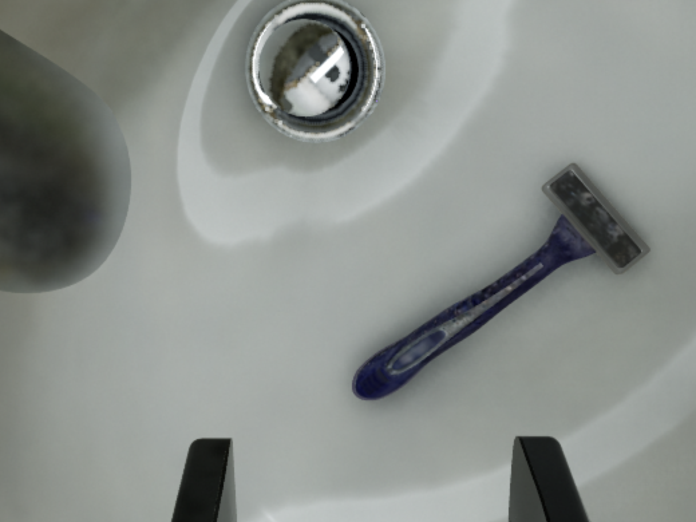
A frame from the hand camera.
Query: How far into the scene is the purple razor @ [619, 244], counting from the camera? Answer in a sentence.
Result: The purple razor @ [619, 244] appears at a camera distance of 32.4 centimetres.
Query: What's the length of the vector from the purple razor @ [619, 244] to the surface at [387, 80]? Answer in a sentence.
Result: The surface at [387, 80] lies at a distance from the purple razor @ [619, 244] of about 10.7 centimetres.
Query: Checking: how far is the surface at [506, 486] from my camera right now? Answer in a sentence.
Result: From where the picture was taken, the surface at [506, 486] is about 35.7 centimetres away.
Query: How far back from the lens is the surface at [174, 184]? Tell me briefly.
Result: The depth at the surface at [174, 184] is 37.2 centimetres.
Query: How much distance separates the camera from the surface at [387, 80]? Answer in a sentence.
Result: In this image, the depth of the surface at [387, 80] is roughly 34.7 centimetres.
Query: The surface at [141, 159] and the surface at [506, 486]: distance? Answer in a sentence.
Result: Between the surface at [141, 159] and the surface at [506, 486], the distance is 19.9 centimetres.
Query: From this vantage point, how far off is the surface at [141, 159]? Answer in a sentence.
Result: The camera sees the surface at [141, 159] at a depth of 36.9 centimetres.
